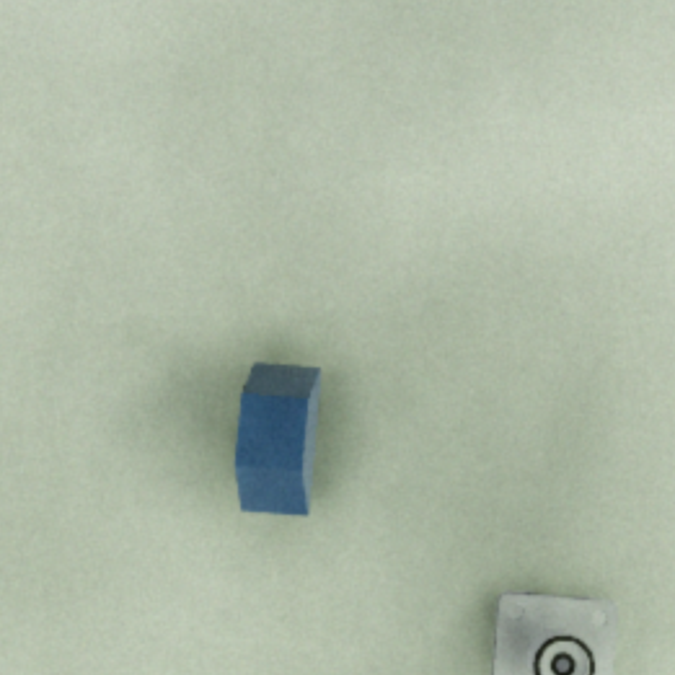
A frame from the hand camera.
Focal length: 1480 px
1. The small blue block at <275, 417> closer than 8.5 cm to the lens? True or false?
false
2. From the small blue block at <275, 417>, how far is the surface at <603, 283>?
5.8 cm
3. What's the z-distance of the surface at <241, 433> from the camera?
19.8 cm
4. What depth would a depth sensor at the camera report for the surface at <47, 482>?
22.4 cm
5. I want to know how far the surface at <19, 658> is from the camera.
22.1 cm
